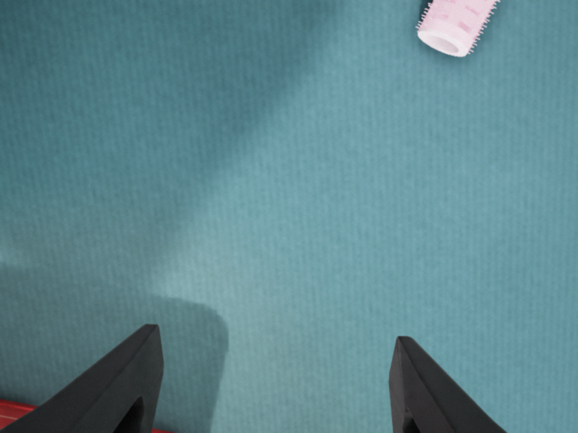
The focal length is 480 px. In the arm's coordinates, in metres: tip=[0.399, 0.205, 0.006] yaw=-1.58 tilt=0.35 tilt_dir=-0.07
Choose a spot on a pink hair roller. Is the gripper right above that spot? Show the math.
Pink hair roller: pixel (442, 31)
Where the gripper would land: (281, 241)
Error right in the picture: about 0.055 m
Error up in the picture: about 0.086 m
Picture right, in the arm's axes = (cos(yaw), sin(yaw)) = (cos(-1.58), sin(-1.58)) = (-0.009, -1.000)
Picture up, in the arm's axes = (-sin(yaw), cos(yaw)) = (1.000, -0.009)
Move = error right * picture right + error up * picture up = 0.055 * (-0.009, -1.000) + 0.086 * (1.000, -0.009) = (0.086, -0.056) m
Goal = tip + move = (0.399, 0.205) + (0.086, -0.056) = (0.485, 0.149) m
Distance to move = sqrt(0.086^2 + (-0.056)^2) = 0.103 m
Lined up (within 0.02 m)? 0.103 >= 0.02, so no
